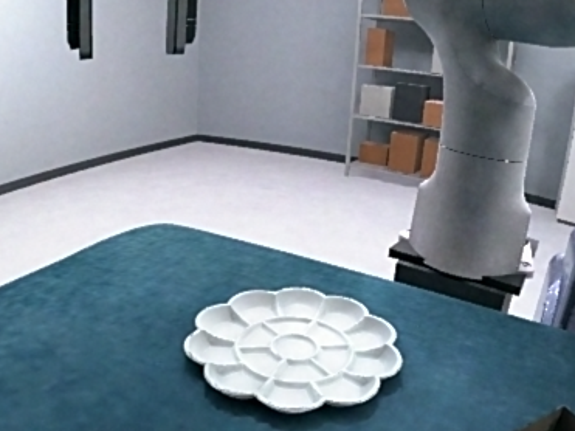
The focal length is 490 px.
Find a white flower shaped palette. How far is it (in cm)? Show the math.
Position in the image: (337, 362)
Edges: (184, 351), (398, 351)
Size in the image = 398 - 184 = 214 px
Real size ≈ 17.2 cm
Depth = focal length · real size / size in the image = 490 · 17.2 / 214 = 39.4 cm
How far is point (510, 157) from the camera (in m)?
0.50
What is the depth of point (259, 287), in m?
0.51
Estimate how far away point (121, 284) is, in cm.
49.4
